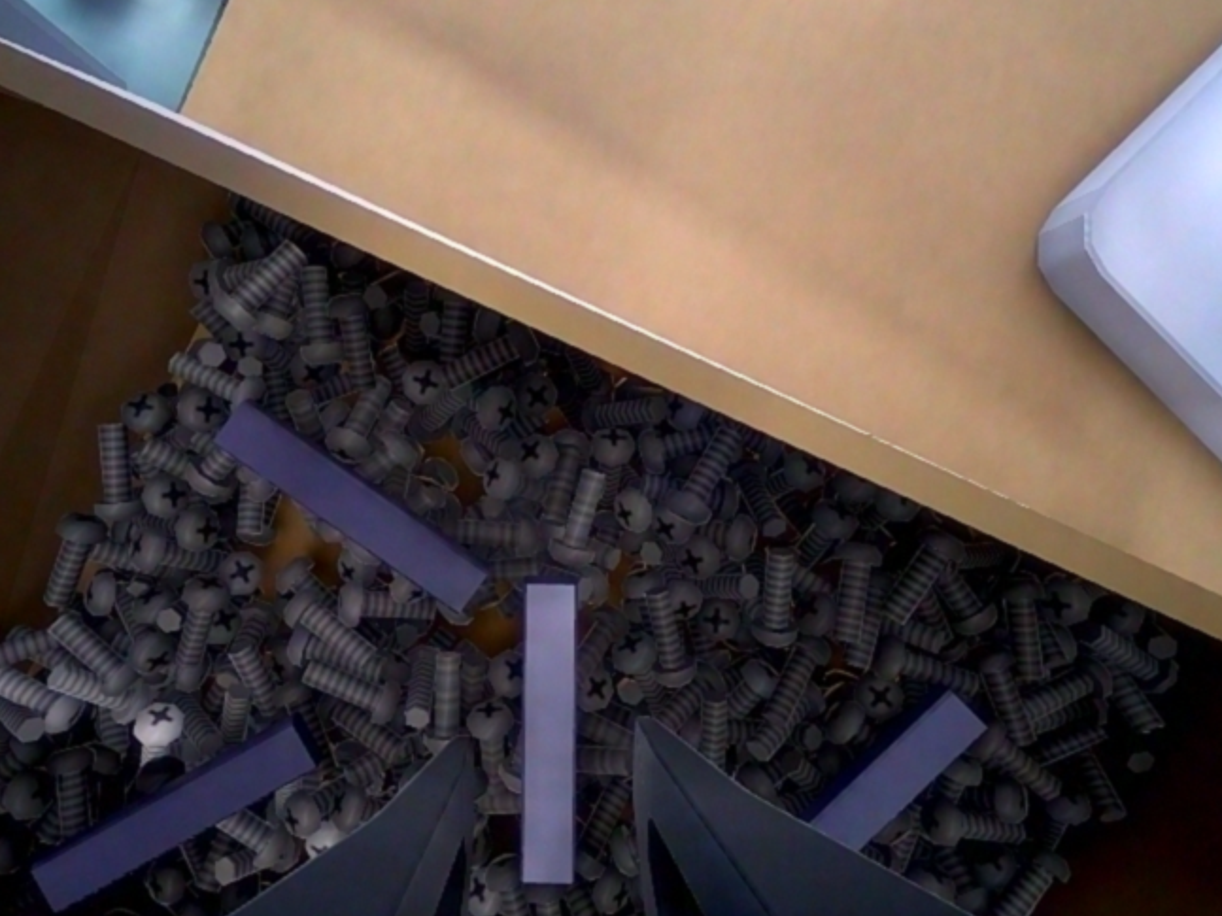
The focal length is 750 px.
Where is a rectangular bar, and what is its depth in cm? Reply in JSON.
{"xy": [554, 641], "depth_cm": 12.8}
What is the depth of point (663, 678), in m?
0.135
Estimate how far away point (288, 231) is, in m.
0.136
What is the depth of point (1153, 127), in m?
0.157
